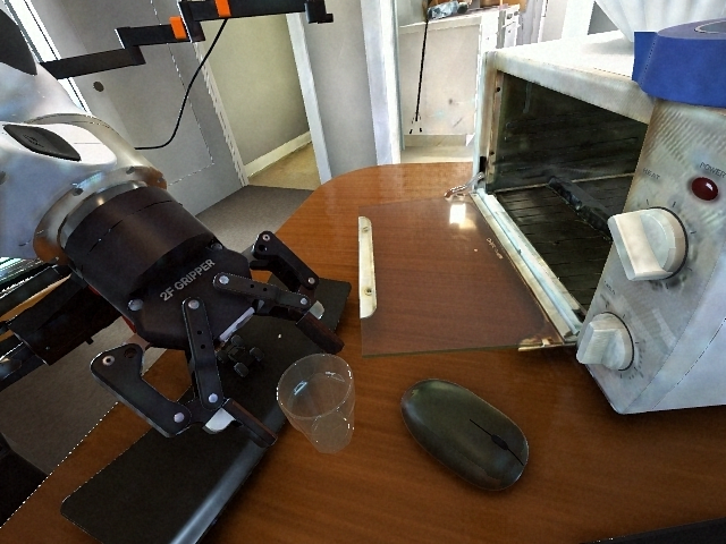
How far is pixel column 710, row 315 from me, looking through this camera? Reply in plain English. Close to 16.5cm.
How far is the white mini oven @ column 667, row 253 from me, looking through this camera? Reply in plain English. Close to 16.6cm.
How far is the dark computer mouse @ column 462, row 417 from me, looking through this camera? Reply in plain English. Close to 23.5cm.
How far is pixel column 469, row 428 from me, looking through this camera? Reply in plain English. Close to 22.9cm.
How far is the clear cup @ column 324, row 416 from me, looking through this camera? Reply in plain English. Close to 21.2cm.
How far is pixel column 598, row 442 from me, looking through this camera? Reply in plain English. Close to 23.6cm.
When you look at this photo, can you tell me which of the two, pixel column 163, row 36 or pixel column 605, row 428, is positioned farther away from the camera that took it? Reply in plain English. The more distant is pixel column 163, row 36.
Identify the one closer to the camera: pixel column 196, row 495 or pixel column 546, row 192. Reply in plain English. Pixel column 196, row 495 is nearer.
